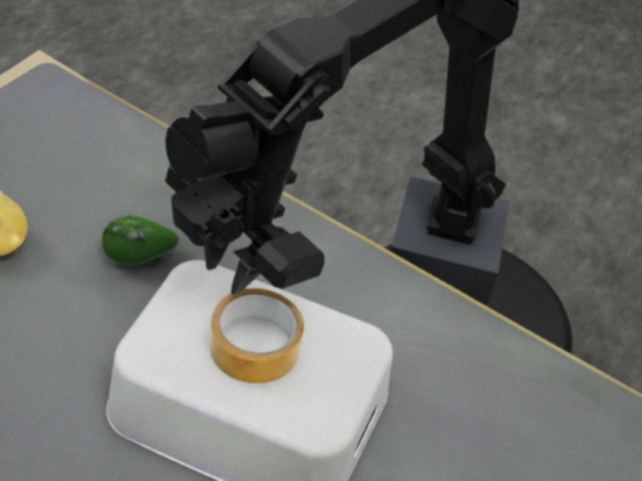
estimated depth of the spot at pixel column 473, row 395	120 cm
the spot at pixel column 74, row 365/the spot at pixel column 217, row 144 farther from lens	the spot at pixel column 74, row 365
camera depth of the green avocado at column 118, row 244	123 cm
